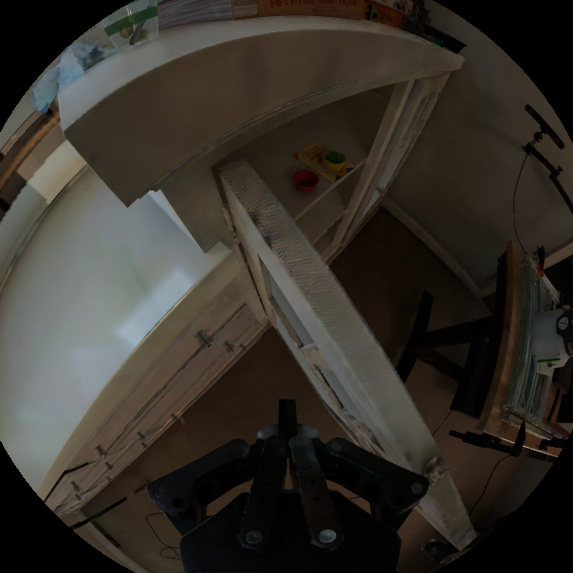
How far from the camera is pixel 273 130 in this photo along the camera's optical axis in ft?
1.861

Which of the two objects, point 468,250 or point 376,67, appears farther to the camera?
point 468,250

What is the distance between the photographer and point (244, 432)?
35.99 inches

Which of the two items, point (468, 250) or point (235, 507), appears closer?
point (235, 507)

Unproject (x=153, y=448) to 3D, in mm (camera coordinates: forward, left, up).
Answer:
(845, 736, -899)

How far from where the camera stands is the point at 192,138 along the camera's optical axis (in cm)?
9.9

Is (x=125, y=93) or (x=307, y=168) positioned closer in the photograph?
(x=125, y=93)

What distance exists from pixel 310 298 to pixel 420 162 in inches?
47.10

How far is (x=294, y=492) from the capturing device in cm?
6.5

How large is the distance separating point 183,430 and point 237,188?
1.209 meters

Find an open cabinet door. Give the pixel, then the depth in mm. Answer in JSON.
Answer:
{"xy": [289, 257], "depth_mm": 140}

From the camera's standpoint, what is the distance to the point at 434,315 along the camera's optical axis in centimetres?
110.3

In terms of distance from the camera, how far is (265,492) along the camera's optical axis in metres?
0.061

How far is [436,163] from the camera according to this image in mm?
808

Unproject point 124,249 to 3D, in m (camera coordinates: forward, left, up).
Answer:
(0.252, 0.227, 0.053)

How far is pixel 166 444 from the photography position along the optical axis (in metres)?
0.861

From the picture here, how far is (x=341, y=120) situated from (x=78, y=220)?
802mm

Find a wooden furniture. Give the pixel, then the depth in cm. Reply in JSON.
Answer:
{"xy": [241, 316], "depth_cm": 53.5}

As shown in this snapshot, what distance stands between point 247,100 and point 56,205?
1.745ft
